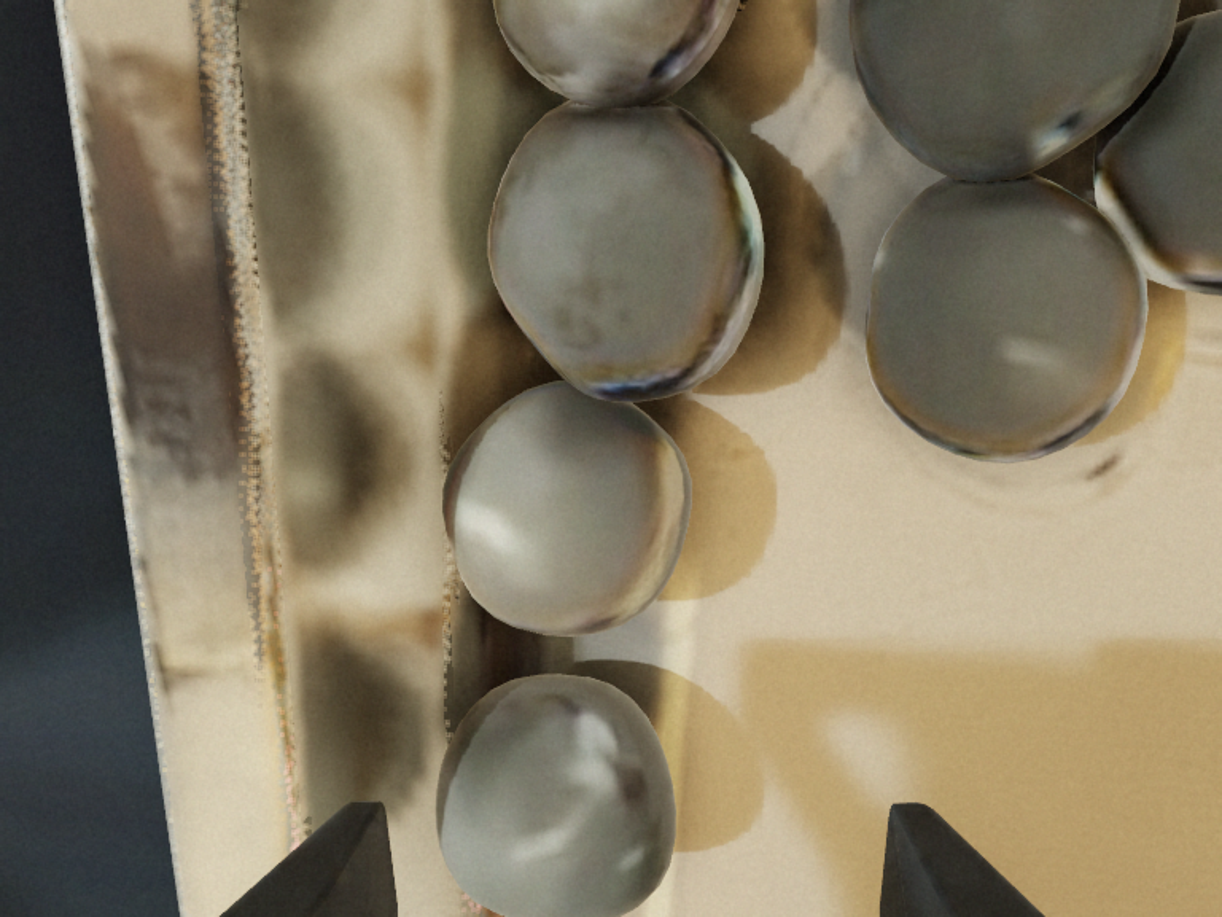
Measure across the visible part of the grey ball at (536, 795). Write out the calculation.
True size ~ 2.9 cm
Endpoints: (435, 795), (674, 795)
Apparent size = 674 - 435 = 239 px
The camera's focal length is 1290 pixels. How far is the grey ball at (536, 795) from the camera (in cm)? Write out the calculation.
Depth = focal length * true size / apparent size = 1290 * 2.9 / 239 = 15.7 cm
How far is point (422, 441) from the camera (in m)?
0.146
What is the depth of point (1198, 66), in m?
0.116
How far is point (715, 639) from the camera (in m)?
0.169
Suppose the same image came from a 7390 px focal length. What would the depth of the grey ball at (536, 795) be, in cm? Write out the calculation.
Depth = focal length * true size / apparent size = 7390 * 2.9 / 239 = 89.7 cm
